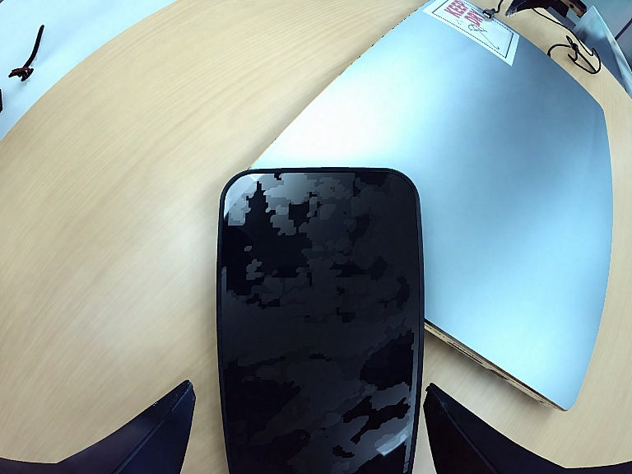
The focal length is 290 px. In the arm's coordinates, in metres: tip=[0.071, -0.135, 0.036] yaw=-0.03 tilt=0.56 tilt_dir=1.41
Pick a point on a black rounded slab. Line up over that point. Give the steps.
Black rounded slab: at (323, 314)
Spot straight below the gripper: (308, 397)
Gap right in the image ≈ 0.005 m
Gap up in the image ≈ 0.033 m
Image right, in the arm's axes = (cos(yaw), sin(yaw)) = (cos(-0.03), sin(-0.03)) = (1.000, -0.030)
Image up, in the arm's axes = (-sin(yaw), cos(yaw)) = (0.030, 1.000)
Move = gap right · image right + gap up · image up = 0.005 · (1.000, -0.030) + 0.033 · (0.030, 1.000) = (0.006, 0.033) m
Goal = tip + move = (0.071, -0.135) + (0.006, 0.033) = (0.077, -0.102) m
Length of the move = √(0.006² + 0.033²) = 0.034 m
Already lined up (within 0.02 m)? 0.034 ≥ 0.02, so no
